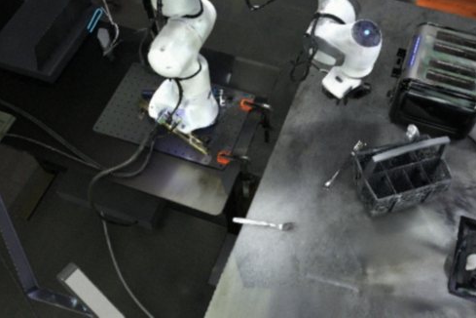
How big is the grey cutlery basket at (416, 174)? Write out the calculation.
Physical size ≈ 24.9 cm
Edges: (355, 187), (445, 161)
Size in pixels = √((445 − 355)² + (187 − 161)²) = 94 px
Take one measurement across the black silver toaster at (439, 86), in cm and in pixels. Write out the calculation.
Physical size ≈ 31.8 cm
Edges: (428, 131), (454, 28)
Size in pixels = √((454 − 428)² + (131 − 28)²) = 106 px
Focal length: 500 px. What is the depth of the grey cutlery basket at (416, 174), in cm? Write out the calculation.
Depth = focal length × physical size / size in pixels = 500 × 24.9 / 94 = 132.4 cm
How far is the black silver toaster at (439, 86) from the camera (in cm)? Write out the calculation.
Depth = focal length × physical size / size in pixels = 500 × 31.8 / 106 = 150.0 cm
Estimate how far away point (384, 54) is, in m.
1.701
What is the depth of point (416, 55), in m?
1.453
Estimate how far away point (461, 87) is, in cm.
142.9
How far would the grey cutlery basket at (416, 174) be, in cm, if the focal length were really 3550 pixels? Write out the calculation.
Depth = focal length × physical size / size in pixels = 3550 × 24.9 / 94 = 940.4 cm
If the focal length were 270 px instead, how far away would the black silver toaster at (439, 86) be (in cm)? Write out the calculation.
Depth = focal length × physical size / size in pixels = 270 × 31.8 / 106 = 81.0 cm
